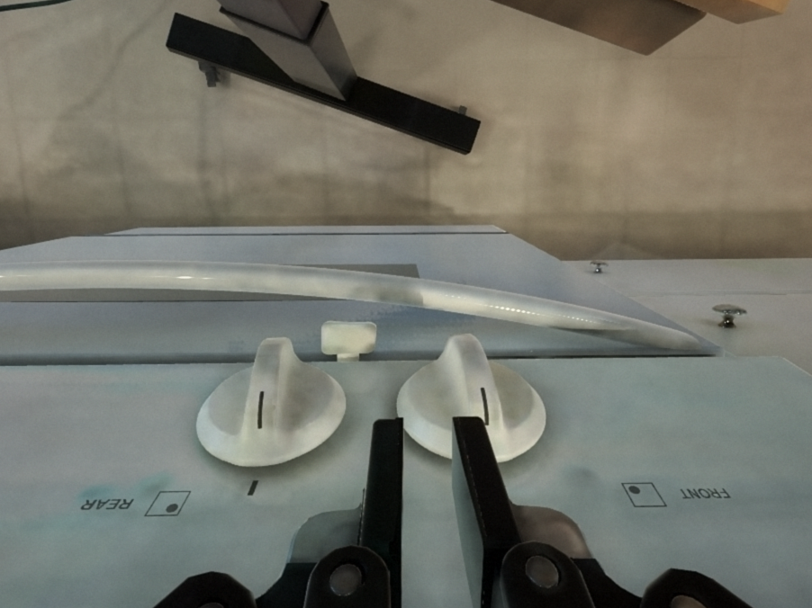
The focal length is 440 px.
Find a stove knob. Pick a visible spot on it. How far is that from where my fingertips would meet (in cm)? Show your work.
Where the fingertips would meet: at (427, 450), depth ≈ 11.0 cm
Stove knob: at (284, 426), depth ≈ 15.0 cm
Forward = object depth - fingertip depth = 15.0 - 11.0 = 4.0 cm
Right of the fingertips ≈ -4.6 cm
Down from the fingertips ≈ 0.9 cm
Straight-line distance = √(forward² + right² + down²) = √(4.0² + (-4.6)² + 0.9²) = 6.2 cm
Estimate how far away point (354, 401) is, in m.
0.186
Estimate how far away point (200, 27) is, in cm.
83.1
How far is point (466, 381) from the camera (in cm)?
15.6
